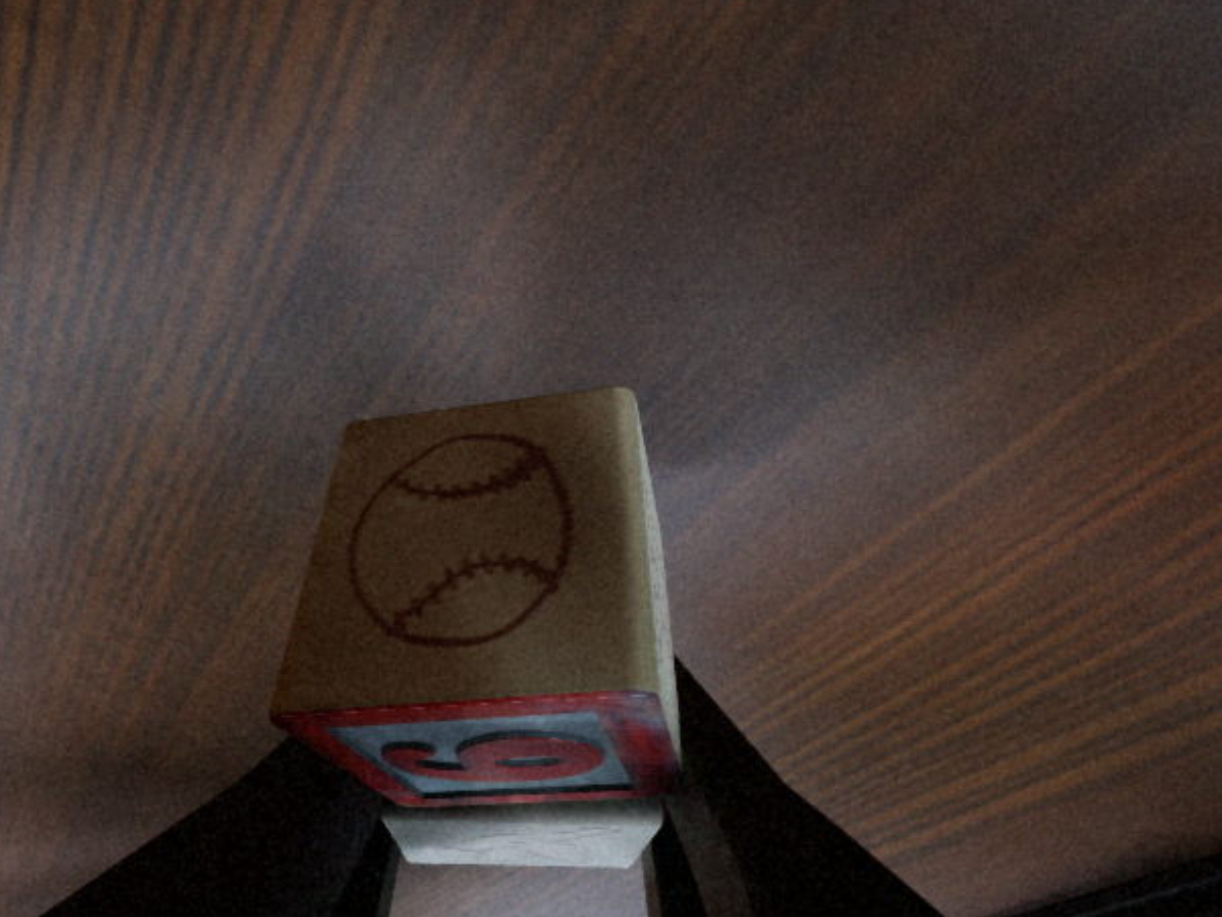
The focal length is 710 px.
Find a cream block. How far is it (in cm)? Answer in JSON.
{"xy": [508, 602], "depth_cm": 5.5}
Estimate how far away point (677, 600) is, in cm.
15.3
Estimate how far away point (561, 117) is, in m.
0.088
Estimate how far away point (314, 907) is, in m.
0.056
